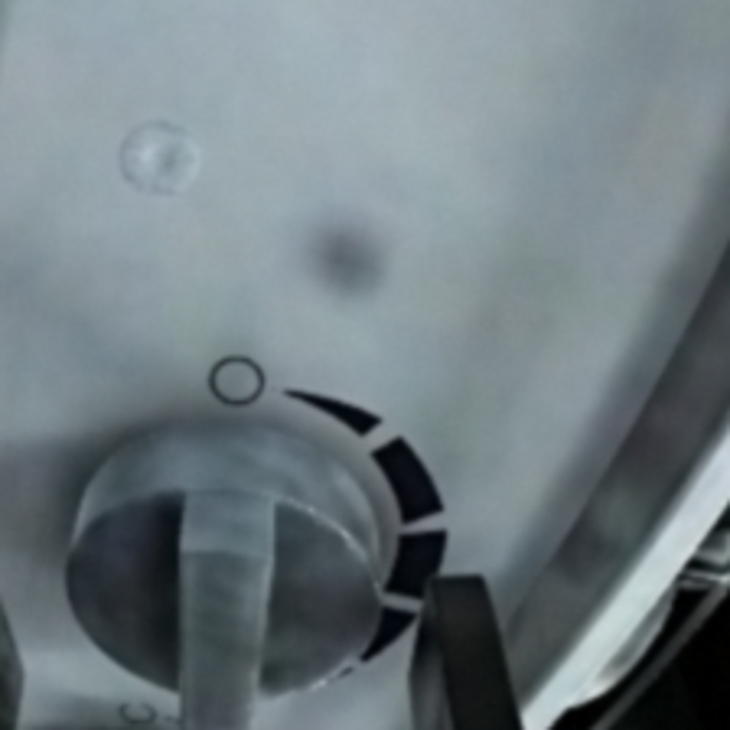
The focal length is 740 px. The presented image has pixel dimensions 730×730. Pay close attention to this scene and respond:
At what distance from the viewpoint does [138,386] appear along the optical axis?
0.09 metres

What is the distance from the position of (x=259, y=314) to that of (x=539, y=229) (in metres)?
0.03

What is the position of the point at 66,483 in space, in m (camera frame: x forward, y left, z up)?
(0.093, 0.040, -0.016)

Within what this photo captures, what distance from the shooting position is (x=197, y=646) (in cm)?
7.7

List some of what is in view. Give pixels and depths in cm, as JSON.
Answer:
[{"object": "hob knob", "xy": [200, 523], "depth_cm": 7.4}]

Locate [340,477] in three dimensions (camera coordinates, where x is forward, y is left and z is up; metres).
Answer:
(0.092, 0.003, -0.014)

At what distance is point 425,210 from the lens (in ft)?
0.27

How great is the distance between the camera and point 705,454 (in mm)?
83

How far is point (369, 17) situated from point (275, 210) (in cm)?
2.3

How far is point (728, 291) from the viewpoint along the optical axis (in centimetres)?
8.6

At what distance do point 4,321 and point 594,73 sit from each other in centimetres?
7.5

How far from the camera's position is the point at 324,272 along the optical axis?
3.30 inches

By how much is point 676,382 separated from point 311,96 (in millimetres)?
58

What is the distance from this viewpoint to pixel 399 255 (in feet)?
0.28

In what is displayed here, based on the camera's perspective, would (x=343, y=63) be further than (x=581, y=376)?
No

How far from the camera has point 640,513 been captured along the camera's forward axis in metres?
0.09
